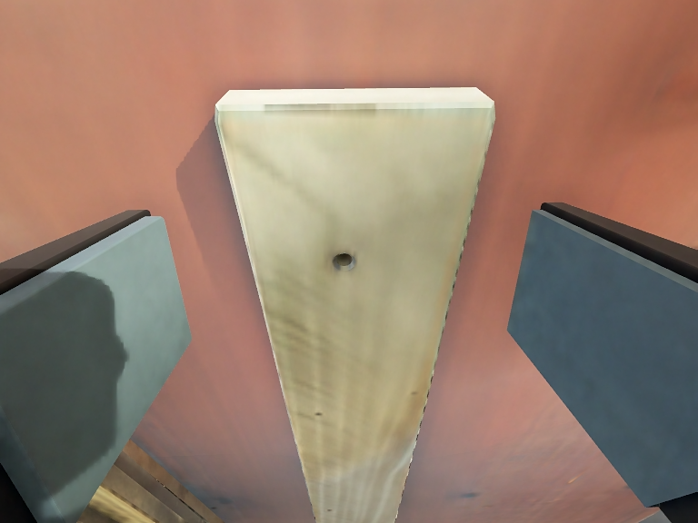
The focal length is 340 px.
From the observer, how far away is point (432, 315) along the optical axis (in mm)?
95

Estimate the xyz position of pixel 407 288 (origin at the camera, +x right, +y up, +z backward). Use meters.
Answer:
(0.015, -0.007, -0.088)

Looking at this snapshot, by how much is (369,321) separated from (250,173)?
5.2cm

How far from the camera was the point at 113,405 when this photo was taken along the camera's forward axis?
0.049 meters

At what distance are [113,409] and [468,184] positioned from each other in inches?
2.84

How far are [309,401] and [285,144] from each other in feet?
0.308

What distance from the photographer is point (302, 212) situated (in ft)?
0.240

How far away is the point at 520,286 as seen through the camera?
0.071 m

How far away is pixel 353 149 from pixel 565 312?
1.85 inches

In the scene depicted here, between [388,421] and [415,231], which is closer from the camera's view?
[415,231]

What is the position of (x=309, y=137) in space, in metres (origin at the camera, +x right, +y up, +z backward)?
(-0.007, 0.023, -0.063)

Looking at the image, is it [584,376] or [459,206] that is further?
[459,206]

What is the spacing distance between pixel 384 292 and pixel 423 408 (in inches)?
2.53

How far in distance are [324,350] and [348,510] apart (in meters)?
0.161

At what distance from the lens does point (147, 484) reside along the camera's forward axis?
167mm

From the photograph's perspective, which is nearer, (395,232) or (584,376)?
(584,376)

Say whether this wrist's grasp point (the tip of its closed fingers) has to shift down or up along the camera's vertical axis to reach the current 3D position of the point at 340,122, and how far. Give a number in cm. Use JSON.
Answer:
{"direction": "up", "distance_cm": 2.9}

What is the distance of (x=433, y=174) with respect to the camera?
0.224 feet

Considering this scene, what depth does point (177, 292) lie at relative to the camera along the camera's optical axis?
0.227 feet

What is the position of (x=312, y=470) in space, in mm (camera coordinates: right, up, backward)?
(-18, -101, -165)

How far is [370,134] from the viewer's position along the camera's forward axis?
0.063 meters

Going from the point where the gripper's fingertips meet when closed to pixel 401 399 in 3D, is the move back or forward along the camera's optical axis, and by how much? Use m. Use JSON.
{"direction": "forward", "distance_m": 0.053}

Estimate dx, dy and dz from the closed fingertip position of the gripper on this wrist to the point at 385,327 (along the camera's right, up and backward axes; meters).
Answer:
(0.010, -0.015, -0.027)

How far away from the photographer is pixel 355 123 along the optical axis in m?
0.062

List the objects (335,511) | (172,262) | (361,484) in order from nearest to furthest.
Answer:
(172,262), (361,484), (335,511)

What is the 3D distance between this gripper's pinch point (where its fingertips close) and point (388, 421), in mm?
89

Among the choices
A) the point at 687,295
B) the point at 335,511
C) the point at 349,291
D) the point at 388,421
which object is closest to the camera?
the point at 687,295
